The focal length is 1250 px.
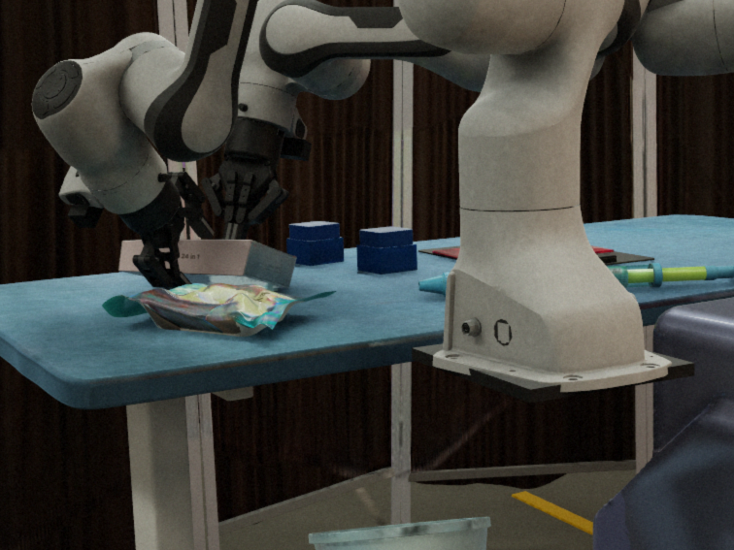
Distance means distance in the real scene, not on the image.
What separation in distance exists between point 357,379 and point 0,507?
28.62 inches

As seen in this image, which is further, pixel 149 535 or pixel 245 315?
pixel 149 535

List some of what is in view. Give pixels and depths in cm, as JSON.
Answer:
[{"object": "toy hand pump", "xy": [633, 276], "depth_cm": 153.1}]

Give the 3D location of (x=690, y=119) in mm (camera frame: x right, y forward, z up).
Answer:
(642, 2482, 308)

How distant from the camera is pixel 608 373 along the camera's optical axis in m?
1.045

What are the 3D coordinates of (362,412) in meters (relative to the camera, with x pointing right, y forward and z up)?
(-0.009, 2.559, -0.281)

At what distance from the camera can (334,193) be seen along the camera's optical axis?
2387 millimetres

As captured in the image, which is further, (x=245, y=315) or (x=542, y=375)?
(x=245, y=315)

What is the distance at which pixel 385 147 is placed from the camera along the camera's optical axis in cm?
243.1

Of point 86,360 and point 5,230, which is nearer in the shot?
point 86,360

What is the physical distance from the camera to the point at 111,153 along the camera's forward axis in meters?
1.381

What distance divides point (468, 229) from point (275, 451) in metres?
1.347

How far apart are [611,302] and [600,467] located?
158.0cm

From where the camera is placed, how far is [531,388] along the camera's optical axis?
1.018 metres

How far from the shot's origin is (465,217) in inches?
44.92

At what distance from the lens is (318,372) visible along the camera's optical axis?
1.254 metres

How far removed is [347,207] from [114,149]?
3.455 ft

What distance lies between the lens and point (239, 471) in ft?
7.703
